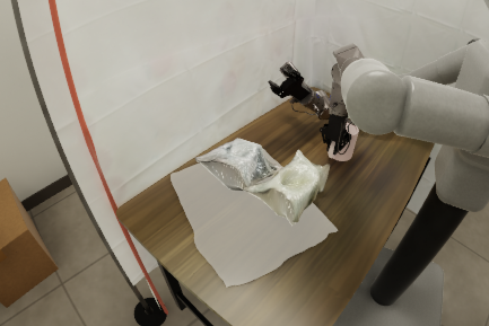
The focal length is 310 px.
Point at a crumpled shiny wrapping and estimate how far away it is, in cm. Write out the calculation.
Pixel: (295, 181)
Edge pixels: (268, 206), (307, 159)
Size in the image = √((307 - 268)² + (206 - 159)²) = 61 px
Physical size ≈ 15.7 cm
Distance = focal length · physical size / size in the image = 310 · 15.7 / 61 = 79.8 cm
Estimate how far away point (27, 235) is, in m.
1.134
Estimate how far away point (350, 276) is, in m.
0.645
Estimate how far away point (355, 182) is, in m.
0.880
